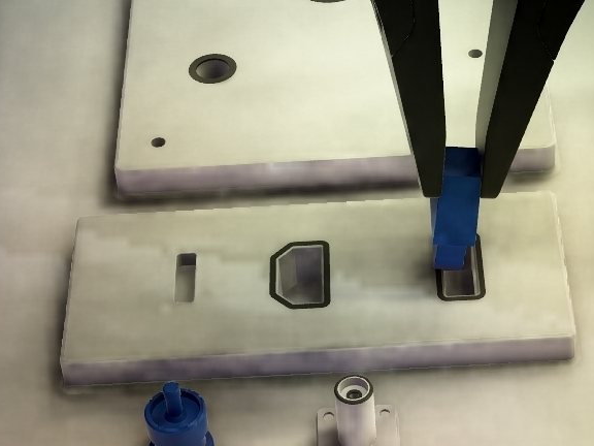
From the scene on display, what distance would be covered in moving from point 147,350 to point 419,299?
0.063 m

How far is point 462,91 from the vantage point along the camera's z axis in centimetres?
49.7

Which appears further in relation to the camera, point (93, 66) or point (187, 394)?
point (93, 66)

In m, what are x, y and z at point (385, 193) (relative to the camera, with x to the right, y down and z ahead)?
(0.022, -0.007, 0.483)

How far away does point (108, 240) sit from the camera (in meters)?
0.465

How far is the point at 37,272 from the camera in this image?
1.545 feet

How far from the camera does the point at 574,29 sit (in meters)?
0.528

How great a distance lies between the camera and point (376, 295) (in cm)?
44.4

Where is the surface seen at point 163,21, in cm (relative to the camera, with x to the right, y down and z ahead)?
(-3.7, -5.5, 52.9)

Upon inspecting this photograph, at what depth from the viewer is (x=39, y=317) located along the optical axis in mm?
459

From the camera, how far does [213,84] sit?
0.506m

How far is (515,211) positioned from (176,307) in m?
0.085

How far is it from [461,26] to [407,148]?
52 mm

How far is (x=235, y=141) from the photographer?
0.488 metres

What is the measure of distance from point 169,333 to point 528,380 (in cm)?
8.2

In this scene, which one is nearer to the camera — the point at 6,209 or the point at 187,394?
the point at 187,394

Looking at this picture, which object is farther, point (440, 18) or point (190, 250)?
point (440, 18)
